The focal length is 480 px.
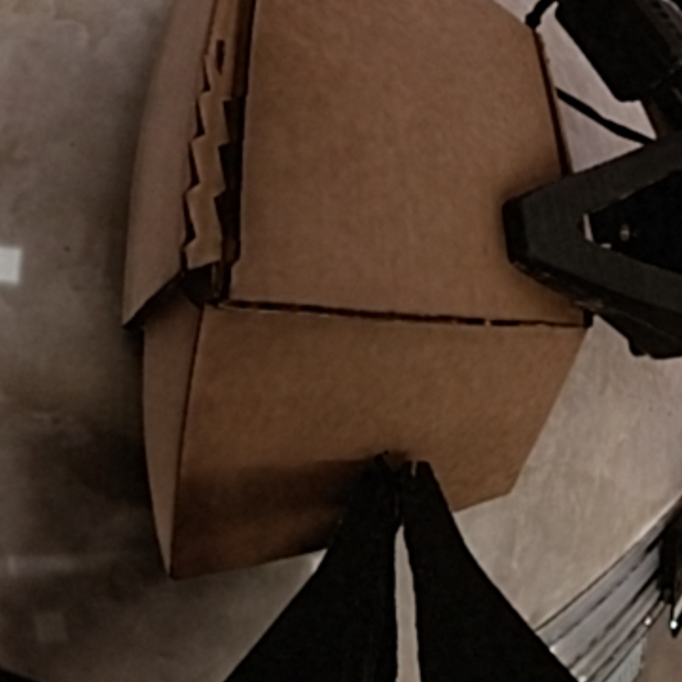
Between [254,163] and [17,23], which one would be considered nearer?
[254,163]

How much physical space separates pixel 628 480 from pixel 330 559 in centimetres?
27.1

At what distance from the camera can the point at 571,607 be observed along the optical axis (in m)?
0.210

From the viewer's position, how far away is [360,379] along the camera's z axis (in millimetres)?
84

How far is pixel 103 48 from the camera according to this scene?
10.6 cm

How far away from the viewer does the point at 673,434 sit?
0.324m

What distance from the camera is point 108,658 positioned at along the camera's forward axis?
3.72 inches

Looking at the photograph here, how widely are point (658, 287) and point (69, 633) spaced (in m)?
0.167

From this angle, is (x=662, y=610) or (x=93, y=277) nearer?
(x=93, y=277)

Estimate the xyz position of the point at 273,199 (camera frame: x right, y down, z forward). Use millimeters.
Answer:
(-10, -21, 69)

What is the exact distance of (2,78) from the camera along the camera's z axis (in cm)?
9.0

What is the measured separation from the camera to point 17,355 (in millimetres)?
93

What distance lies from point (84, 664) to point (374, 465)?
0.304ft

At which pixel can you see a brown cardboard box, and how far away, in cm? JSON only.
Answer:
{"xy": [336, 266], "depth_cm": 7.4}

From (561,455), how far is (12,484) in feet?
0.727

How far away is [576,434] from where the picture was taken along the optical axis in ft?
0.731

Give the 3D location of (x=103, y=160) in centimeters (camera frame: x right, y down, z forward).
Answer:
(-6.3, -4.5, 10.7)

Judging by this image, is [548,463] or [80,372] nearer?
[80,372]
